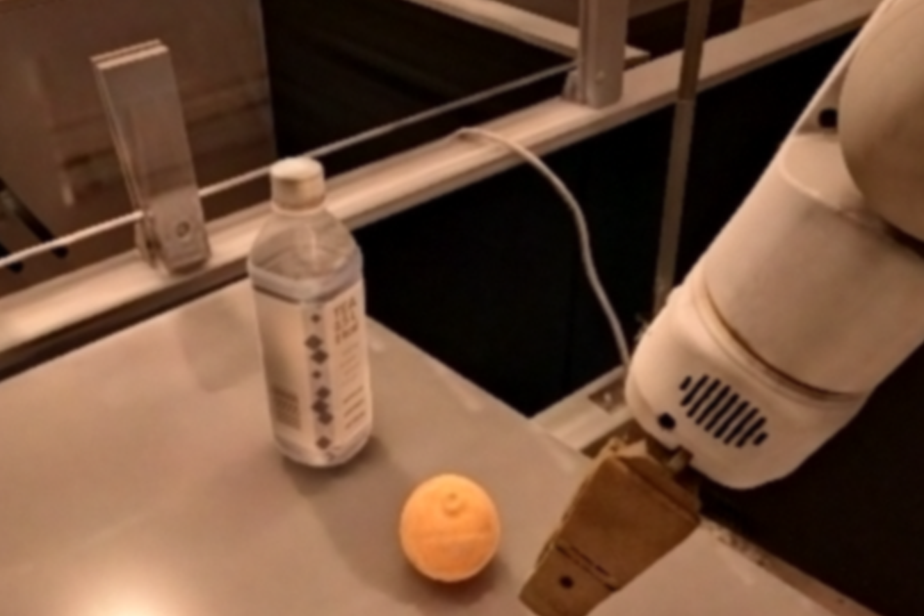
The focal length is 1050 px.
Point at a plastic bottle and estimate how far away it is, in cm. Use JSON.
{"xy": [290, 286], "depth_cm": 59.6}
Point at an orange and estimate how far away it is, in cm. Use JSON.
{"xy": [457, 521], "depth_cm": 57.5}
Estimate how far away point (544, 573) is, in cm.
45.0
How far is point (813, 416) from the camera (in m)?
0.37
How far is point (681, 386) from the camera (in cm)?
38.5
